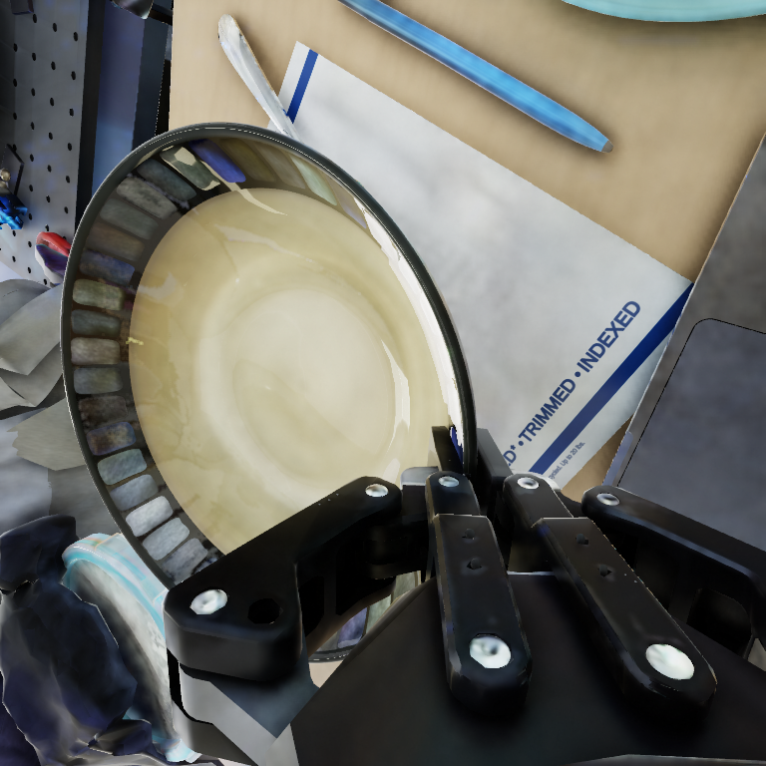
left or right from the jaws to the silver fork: Left.
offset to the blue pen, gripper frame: 0.3 cm left, then 15.0 cm up, then 9.5 cm forward.
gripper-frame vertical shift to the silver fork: 16.9 cm up.
